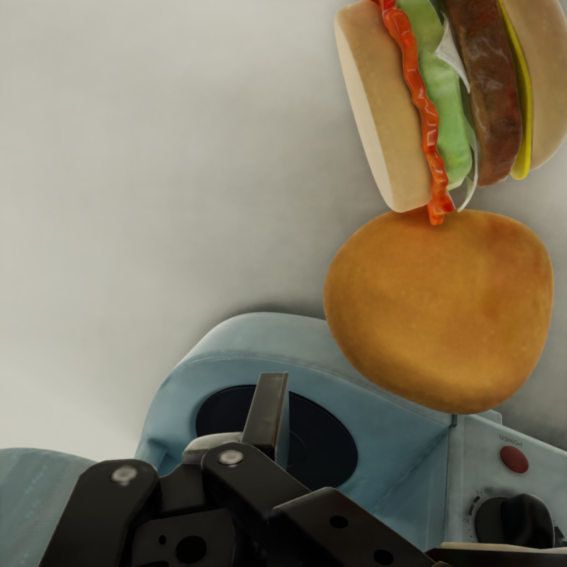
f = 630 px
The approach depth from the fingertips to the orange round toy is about 3.5 cm.
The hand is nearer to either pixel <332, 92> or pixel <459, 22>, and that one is pixel <459, 22>.
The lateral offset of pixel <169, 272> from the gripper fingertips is 11.7 cm left.
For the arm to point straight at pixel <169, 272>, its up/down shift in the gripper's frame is 1.2 cm down.
